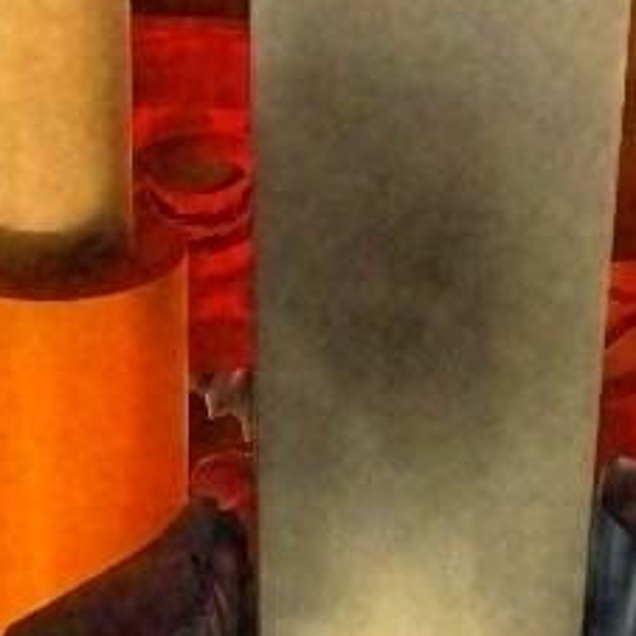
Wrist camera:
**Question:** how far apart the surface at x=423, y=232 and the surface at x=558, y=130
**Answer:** 0.9 centimetres.

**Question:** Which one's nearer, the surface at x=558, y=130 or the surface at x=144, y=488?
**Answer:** The surface at x=558, y=130.

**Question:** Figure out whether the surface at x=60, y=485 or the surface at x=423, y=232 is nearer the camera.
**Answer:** The surface at x=423, y=232.

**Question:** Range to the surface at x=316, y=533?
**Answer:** 9.7 centimetres.

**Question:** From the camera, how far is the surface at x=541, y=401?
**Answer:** 9.4 centimetres.

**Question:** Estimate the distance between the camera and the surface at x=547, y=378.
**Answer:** 9.3 centimetres.

